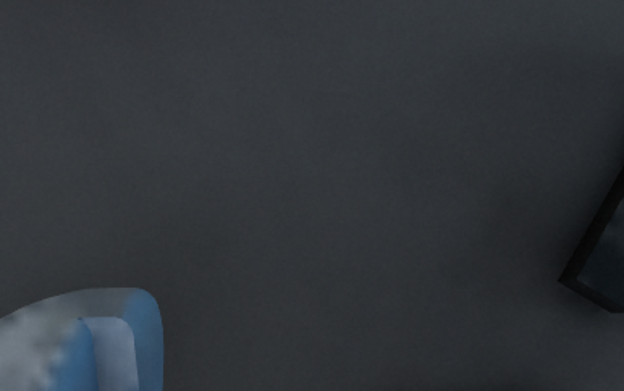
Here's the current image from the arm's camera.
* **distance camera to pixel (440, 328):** 149 mm
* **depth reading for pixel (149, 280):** 147 mm
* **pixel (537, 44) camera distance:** 153 mm
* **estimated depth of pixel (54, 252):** 147 mm
